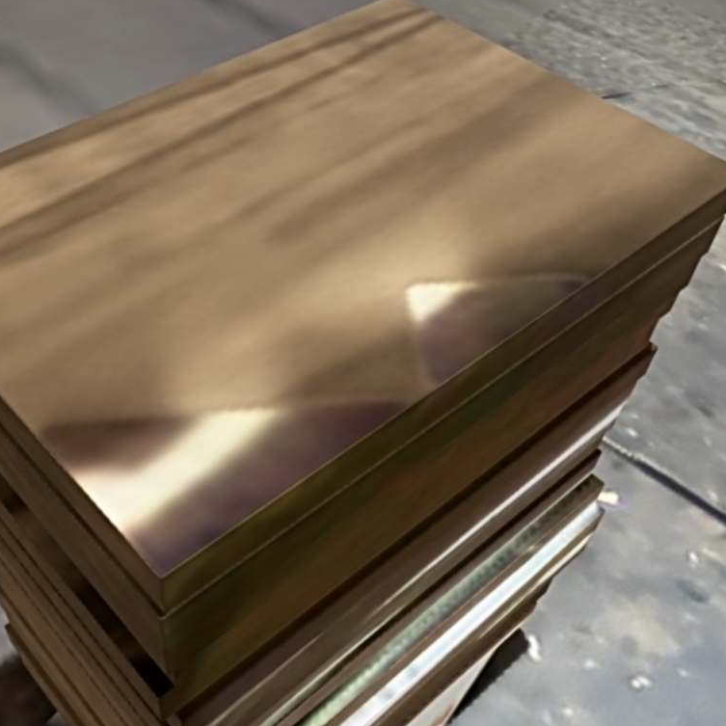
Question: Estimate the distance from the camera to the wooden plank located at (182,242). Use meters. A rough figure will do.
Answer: 0.19 m.

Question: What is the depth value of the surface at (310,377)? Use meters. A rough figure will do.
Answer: 0.16 m.

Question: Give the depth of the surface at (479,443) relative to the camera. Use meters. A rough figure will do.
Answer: 0.21 m.

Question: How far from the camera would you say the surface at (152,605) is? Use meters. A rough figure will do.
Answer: 0.14 m.

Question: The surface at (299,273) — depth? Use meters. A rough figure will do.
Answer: 0.18 m.

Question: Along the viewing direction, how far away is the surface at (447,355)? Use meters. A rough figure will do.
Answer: 0.17 m.

